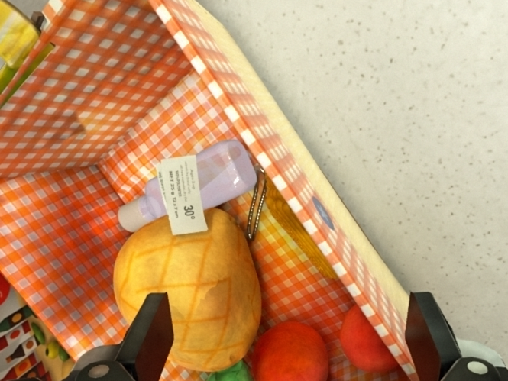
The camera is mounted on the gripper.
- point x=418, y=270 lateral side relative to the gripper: right
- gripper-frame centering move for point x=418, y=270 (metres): right by 0.078 / down by 0.043
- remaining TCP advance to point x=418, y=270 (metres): 0.096
